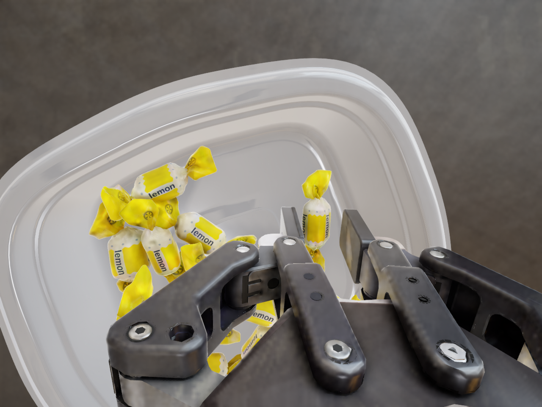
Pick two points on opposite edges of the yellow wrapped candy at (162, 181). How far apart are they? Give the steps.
Real span ≈ 5.1 cm
Opposite edges: (105, 206), (213, 161)
Apparent span = √((213 − 105)² + (206 − 161)²) = 117 px
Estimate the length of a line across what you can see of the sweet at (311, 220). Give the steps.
Real span ≈ 1.5 cm
Opposite edges: (301, 220), (330, 220)
Apparent span = 330 − 301 = 29 px
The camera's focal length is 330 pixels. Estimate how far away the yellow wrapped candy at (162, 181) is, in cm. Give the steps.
Depth = focal length × real span ÷ apparent span = 330 × 5.1 ÷ 117 = 14.4 cm
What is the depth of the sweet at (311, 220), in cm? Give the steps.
Depth = focal length × real span ÷ apparent span = 330 × 1.5 ÷ 29 = 17.1 cm
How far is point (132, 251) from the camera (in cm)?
15.4
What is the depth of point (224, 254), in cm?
11.4
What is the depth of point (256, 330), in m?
0.184
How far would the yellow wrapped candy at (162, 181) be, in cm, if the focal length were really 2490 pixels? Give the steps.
Depth = focal length × real span ÷ apparent span = 2490 × 5.1 ÷ 117 = 108.5 cm
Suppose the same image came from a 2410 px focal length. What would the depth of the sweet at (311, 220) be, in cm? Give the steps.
Depth = focal length × real span ÷ apparent span = 2410 × 1.5 ÷ 29 = 124.7 cm
